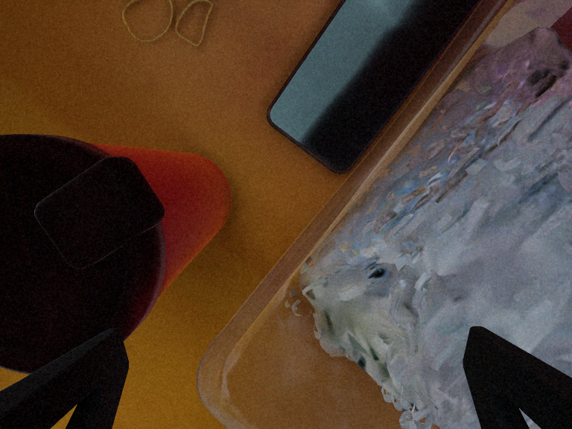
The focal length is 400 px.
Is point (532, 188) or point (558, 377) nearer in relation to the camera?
point (558, 377)

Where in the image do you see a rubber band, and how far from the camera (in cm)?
(171, 16), 28.8 cm

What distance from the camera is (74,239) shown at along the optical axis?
0.407 feet

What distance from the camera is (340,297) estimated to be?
26.6 cm

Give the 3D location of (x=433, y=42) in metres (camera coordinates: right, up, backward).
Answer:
(0.103, 0.120, -0.276)

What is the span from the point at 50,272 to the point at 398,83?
246 mm

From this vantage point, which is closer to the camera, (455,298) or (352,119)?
(455,298)

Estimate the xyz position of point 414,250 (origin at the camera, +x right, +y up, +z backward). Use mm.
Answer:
(73, -21, -226)

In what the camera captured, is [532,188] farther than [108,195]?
Yes

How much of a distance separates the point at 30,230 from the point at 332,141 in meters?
0.208

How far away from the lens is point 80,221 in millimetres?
123

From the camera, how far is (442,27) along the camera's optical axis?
0.274 meters

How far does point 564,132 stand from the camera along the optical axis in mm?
217

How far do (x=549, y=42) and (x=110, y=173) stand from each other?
0.800 ft

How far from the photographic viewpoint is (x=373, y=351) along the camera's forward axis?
26.0 cm

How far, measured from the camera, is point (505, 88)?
231mm

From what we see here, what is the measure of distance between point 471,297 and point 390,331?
2.20 inches

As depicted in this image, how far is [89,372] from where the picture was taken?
9.1 centimetres
